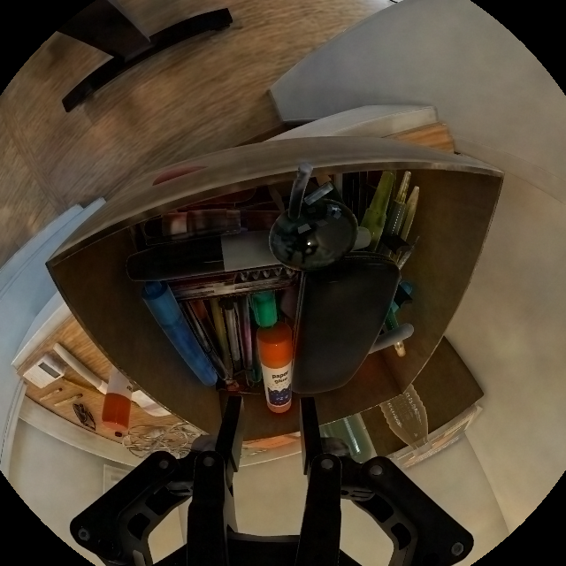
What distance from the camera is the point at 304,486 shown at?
452 mm

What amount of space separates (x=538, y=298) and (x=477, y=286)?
0.353 feet

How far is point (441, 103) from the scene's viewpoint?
0.436 feet

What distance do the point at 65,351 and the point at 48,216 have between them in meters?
0.98

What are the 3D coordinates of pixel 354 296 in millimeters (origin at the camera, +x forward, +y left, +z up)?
(123, -39, -7)

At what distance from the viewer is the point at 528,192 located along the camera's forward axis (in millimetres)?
108

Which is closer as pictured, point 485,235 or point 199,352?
point 485,235

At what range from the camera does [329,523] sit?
0.138ft

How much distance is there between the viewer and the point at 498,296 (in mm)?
200

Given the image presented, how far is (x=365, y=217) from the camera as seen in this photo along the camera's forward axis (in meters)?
0.14

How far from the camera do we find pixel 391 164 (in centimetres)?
6.3

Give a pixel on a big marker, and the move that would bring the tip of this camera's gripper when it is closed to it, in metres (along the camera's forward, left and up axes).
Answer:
(199, 250), offset (-0.014, 0.032, 0.083)

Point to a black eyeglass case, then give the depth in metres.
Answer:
[340,348], 0.154 metres

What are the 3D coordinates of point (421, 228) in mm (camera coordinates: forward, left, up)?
(146, -101, 39)

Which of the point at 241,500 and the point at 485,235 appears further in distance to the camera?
the point at 241,500

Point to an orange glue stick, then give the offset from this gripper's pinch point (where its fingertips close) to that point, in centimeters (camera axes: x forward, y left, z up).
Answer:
[276,383], offset (6.6, 0.0, -1.5)

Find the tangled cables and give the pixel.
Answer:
(172,426)

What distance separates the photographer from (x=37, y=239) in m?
0.44

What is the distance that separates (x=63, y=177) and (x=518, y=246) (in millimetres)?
1283

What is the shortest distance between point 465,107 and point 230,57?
82.3cm

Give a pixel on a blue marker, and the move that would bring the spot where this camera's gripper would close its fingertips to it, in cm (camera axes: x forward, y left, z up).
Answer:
(157, 291), offset (-0.7, 5.8, 6.4)

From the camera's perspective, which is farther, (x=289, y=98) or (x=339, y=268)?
(x=289, y=98)
